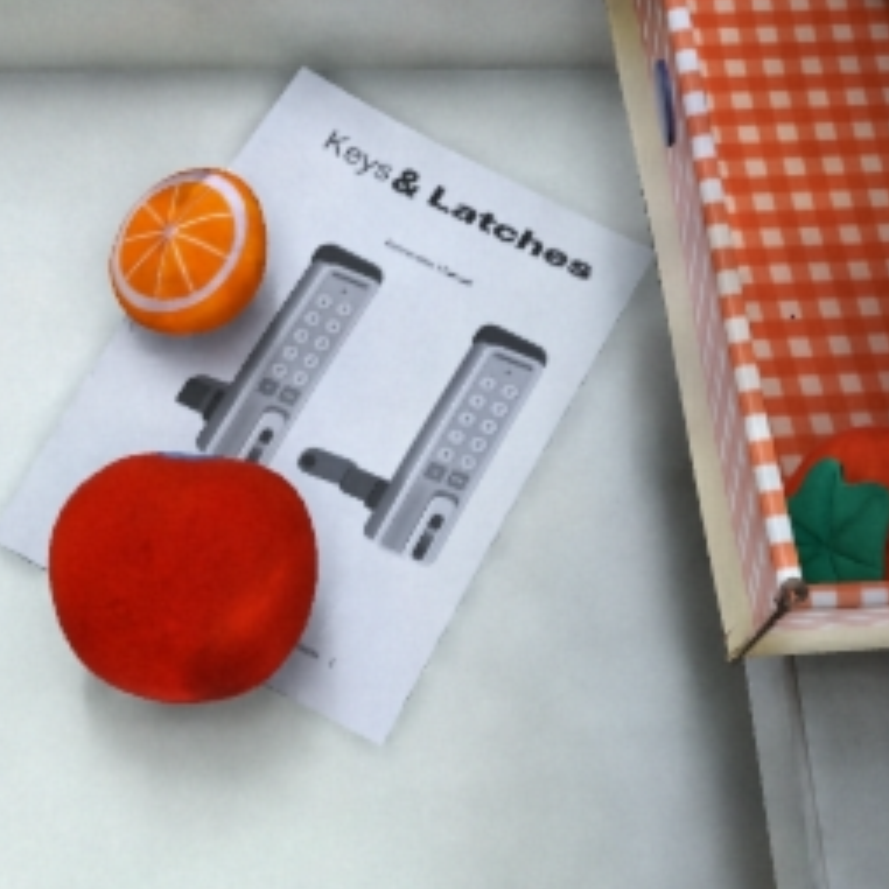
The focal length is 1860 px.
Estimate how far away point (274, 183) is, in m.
0.661
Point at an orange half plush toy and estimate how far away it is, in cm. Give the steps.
Pixel: (201, 264)
Edge pixels: (187, 171), (187, 336)
Apparent size = 336 − 171 = 165 px
Actual size ≈ 5.6 cm
Depth = focal length × actual size ÷ apparent size = 1860 × 5.6 ÷ 165 = 63.1 cm
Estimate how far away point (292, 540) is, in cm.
54.9
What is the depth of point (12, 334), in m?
0.642
